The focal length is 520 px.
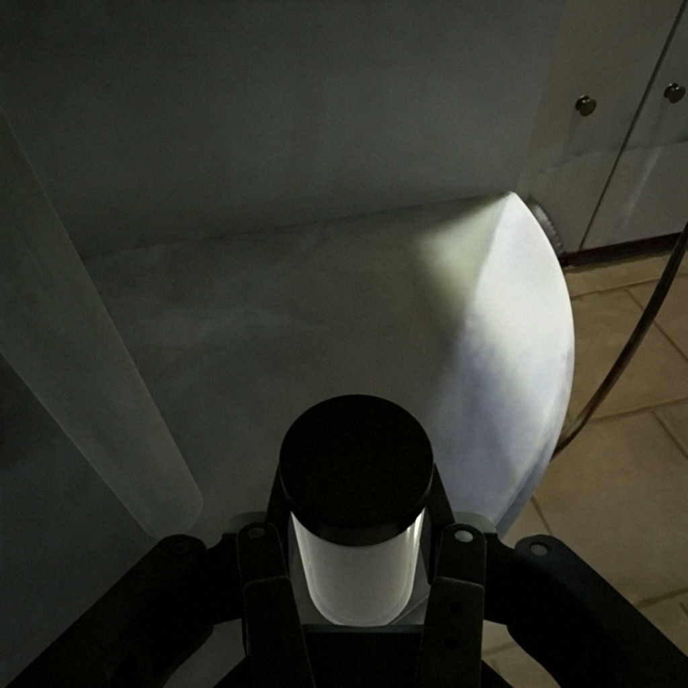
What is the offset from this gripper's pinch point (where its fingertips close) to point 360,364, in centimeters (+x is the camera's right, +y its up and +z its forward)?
(0.5, 3.9, 11.2)

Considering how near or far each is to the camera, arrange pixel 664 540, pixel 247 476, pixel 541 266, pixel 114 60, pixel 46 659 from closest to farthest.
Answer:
pixel 46 659 → pixel 247 476 → pixel 114 60 → pixel 541 266 → pixel 664 540

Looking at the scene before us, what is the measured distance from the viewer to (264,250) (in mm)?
366

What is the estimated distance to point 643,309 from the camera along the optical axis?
1165 millimetres

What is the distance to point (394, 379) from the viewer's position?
292 mm

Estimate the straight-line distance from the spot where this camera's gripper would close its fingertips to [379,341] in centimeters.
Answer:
13.5

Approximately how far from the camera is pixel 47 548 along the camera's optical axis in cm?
23.3

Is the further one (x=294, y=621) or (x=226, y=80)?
(x=226, y=80)

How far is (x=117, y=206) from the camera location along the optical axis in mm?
343

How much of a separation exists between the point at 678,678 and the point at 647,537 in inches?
34.90

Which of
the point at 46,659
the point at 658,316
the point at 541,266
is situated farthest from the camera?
the point at 658,316

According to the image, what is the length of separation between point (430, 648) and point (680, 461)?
1018mm

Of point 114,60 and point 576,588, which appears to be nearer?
point 576,588

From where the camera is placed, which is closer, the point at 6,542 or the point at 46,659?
the point at 46,659

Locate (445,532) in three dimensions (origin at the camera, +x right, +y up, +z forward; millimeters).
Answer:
(27, -51, 139)

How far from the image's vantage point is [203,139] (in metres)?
0.32

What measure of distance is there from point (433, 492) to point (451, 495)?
3.61 inches

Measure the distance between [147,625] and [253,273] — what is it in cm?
26.0

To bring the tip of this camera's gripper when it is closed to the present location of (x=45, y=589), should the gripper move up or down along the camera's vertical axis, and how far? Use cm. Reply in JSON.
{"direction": "down", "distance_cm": 5.5}

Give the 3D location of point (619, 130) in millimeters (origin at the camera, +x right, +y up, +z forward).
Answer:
(510, 395, 959)

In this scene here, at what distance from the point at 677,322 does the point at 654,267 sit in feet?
0.60

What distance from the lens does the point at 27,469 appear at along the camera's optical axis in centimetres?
25.8

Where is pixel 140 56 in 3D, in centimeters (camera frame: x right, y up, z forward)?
(-11.1, 15.7, 28.2)

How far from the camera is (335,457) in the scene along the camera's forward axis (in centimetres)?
14.6

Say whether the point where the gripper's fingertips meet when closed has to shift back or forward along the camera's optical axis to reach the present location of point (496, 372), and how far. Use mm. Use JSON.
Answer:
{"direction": "forward", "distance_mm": 107}

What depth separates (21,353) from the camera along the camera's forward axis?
0.13 meters

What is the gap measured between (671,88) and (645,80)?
0.201 feet
